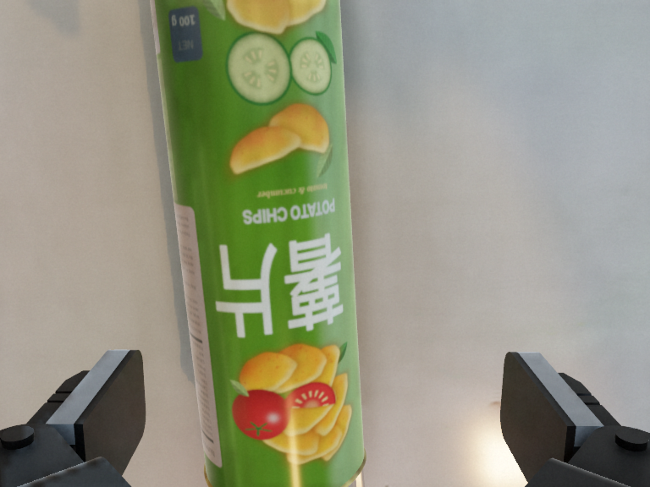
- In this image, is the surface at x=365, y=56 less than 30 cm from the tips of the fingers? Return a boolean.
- True
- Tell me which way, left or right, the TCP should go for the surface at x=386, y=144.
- Right, I think.
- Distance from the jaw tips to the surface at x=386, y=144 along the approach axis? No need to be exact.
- That'd be 13 cm.
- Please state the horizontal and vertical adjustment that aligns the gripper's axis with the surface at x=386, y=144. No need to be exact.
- It's 3 cm to the right and 5 cm up.
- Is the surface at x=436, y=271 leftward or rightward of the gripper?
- Hmm, right.
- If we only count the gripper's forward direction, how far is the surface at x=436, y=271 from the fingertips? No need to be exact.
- About 13 cm.
